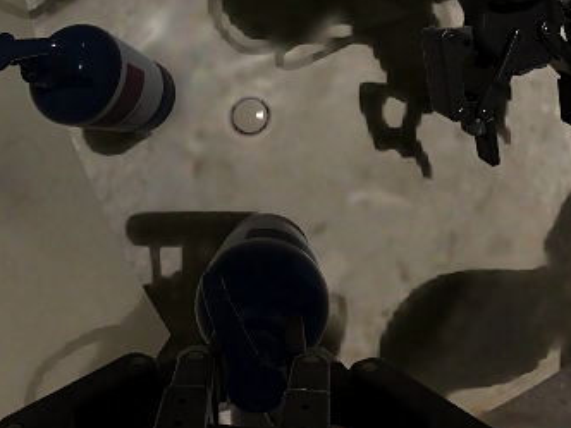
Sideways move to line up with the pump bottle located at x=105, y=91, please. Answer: Left: 0.102 m
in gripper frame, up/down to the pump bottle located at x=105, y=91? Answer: Up: 0.125 m
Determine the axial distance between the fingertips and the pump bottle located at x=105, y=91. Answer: 0.068 m
